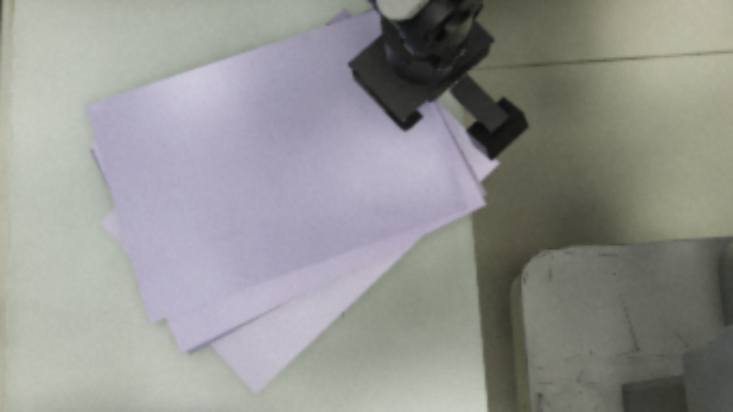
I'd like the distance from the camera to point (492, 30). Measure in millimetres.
About 1801 millimeters

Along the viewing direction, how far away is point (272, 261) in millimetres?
About 978 millimeters

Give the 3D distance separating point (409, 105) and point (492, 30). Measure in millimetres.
About 979 millimeters

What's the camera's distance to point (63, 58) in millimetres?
About 1031 millimeters

